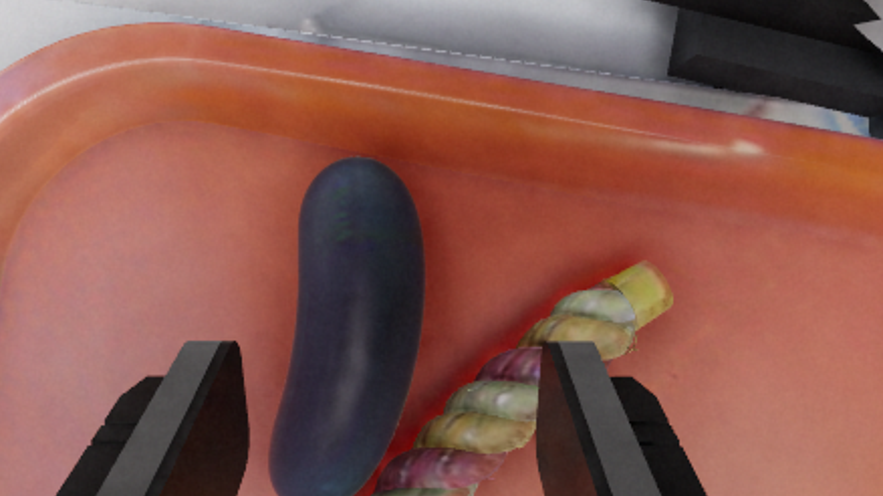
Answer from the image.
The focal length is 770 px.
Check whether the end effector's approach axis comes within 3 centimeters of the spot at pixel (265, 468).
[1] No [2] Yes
[1]
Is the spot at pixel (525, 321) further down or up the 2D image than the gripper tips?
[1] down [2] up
[2]
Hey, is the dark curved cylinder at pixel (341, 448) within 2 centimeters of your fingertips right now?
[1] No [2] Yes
[1]
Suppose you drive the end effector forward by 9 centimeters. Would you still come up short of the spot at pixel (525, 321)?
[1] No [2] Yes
[1]
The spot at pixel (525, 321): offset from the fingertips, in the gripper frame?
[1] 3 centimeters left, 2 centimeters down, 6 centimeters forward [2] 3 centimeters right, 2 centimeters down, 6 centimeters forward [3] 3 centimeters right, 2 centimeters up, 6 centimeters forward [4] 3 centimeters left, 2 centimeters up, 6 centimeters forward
[2]
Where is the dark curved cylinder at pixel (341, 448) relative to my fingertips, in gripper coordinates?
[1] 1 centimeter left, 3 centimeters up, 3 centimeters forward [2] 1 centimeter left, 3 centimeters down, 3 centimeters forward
[2]
